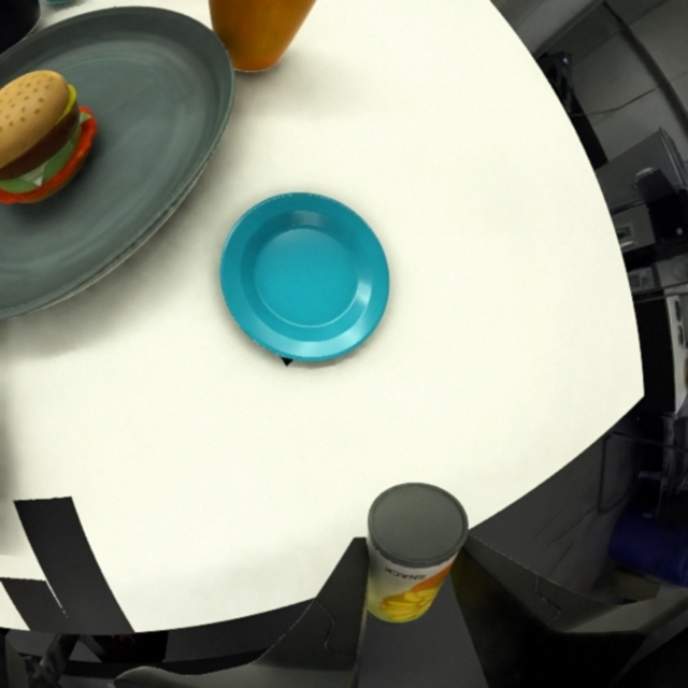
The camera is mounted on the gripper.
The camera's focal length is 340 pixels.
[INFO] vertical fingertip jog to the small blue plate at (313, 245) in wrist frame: 4.4in up
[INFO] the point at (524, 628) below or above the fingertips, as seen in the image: below
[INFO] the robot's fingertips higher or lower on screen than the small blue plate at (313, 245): lower
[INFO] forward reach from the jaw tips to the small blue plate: 4.4in
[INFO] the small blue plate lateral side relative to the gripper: left
